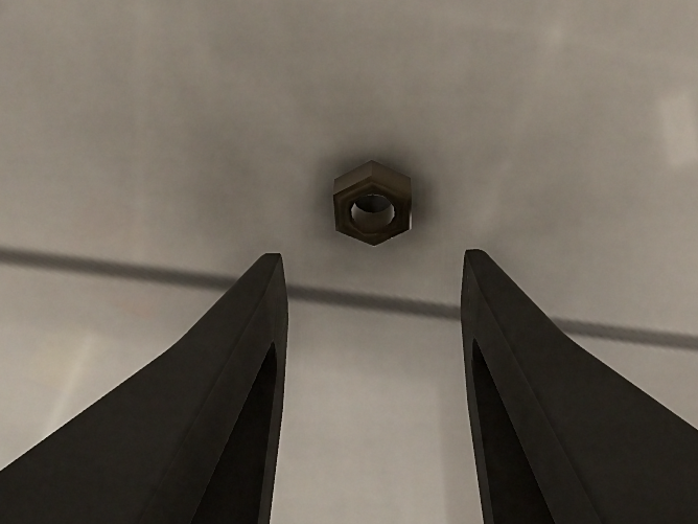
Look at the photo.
**Which is farther from the spot the photo was taken from, the point at x=265, y=412 or the point at x=237, y=384?**
point at x=265, y=412

**Which lies at the greater depth: the point at x=220, y=427 or the dark metal nut at x=373, y=226?**
dark metal nut at x=373, y=226

**Compute the depth of the point at x=530, y=333 in camera coordinates. Use millimeters. Digits only.**
82

